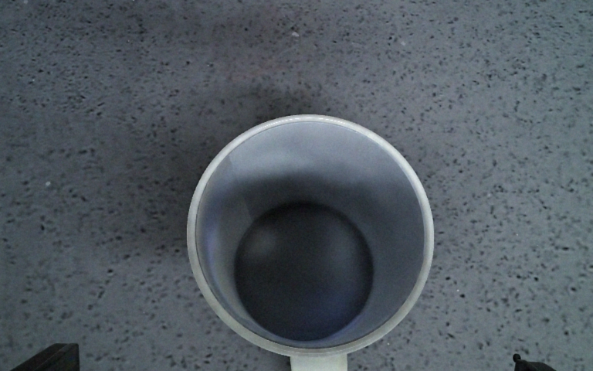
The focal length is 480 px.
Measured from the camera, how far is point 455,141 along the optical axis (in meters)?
0.28

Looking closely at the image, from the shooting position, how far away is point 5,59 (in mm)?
288

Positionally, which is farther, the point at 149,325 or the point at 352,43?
the point at 352,43

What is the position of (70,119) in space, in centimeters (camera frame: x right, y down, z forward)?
(-12.9, -3.8, 27.6)

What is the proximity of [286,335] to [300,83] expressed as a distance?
0.14m

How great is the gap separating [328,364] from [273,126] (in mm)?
82

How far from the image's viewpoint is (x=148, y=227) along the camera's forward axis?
0.844 ft

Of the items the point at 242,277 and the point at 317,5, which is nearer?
the point at 242,277

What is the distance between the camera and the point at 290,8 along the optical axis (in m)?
0.30

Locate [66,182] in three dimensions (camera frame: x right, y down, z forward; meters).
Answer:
(-0.126, -0.002, 0.265)

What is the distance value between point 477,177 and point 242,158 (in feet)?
0.49

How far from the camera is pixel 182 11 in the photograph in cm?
30.1

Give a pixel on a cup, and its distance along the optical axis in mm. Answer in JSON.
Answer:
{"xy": [275, 219], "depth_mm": 255}

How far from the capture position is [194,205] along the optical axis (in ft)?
0.53

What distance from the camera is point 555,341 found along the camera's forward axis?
242 millimetres

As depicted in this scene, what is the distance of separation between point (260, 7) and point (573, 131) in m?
0.20

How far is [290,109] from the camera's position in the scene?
28.0 centimetres

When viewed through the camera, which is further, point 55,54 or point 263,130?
point 55,54
